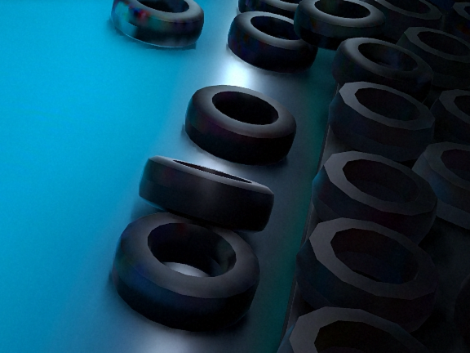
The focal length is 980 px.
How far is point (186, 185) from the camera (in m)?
0.245
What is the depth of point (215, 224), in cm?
24.7
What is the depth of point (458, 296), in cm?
23.3
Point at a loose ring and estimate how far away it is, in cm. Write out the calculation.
Location: (266, 125)
Edges: (186, 107), (292, 143)
Apparent span = √((292 − 186)² + (143 − 107)²) = 112 px
Real span ≈ 3.5 cm
Depth = focal length × real span / apparent span = 980 × 3.5 / 112 = 30.6 cm
